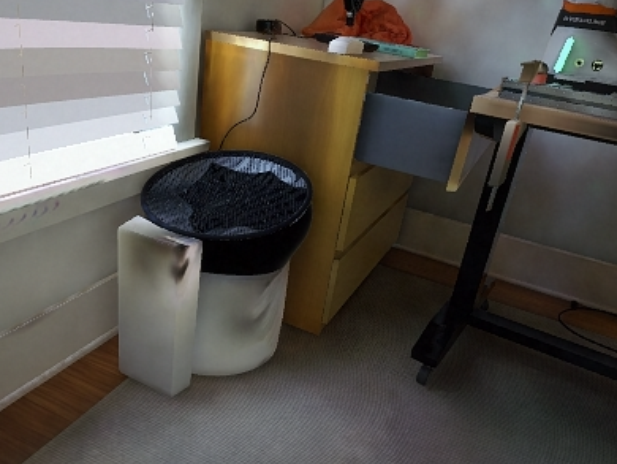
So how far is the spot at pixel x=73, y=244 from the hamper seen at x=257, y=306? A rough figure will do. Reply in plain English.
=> Roughly 0.4 meters.
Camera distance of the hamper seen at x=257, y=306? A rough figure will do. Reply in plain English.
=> 1.2 meters.
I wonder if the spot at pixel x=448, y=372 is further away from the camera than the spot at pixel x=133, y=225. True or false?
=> true
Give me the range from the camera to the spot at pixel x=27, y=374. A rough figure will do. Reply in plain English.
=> Estimated at 1.1 meters.
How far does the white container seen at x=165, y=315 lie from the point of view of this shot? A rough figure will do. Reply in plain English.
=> Looks like 1.1 meters.
